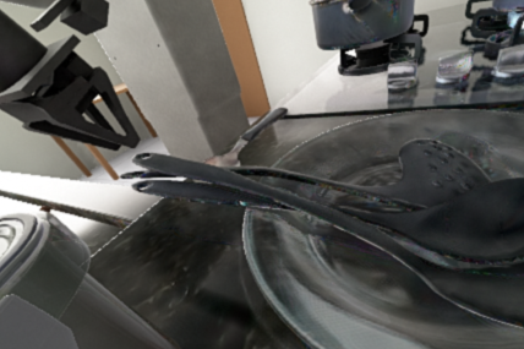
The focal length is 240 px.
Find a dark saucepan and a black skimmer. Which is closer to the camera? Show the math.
Dark saucepan: at (366, 15), depth: about 34.7 cm
Black skimmer: at (424, 180), depth: about 17.2 cm
Depths: 17.2 < 34.7
Answer: black skimmer
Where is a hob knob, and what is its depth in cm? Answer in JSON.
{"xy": [447, 66], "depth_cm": 29.8}
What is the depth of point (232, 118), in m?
0.577
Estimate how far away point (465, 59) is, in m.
0.286
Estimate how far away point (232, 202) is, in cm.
15.6
